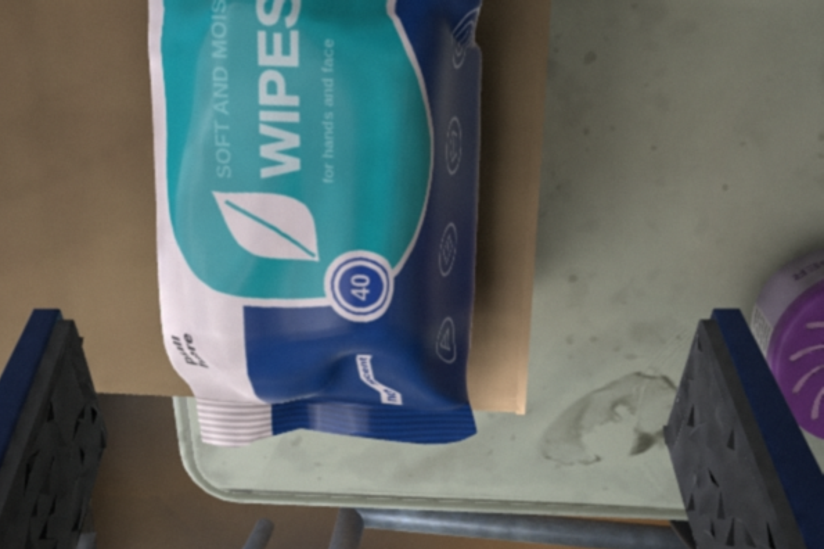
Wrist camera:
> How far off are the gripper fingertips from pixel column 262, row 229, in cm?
6.9
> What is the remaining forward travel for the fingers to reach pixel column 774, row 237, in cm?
17.9
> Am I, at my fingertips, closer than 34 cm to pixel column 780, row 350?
yes
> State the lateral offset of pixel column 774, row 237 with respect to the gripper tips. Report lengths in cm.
14.4 right
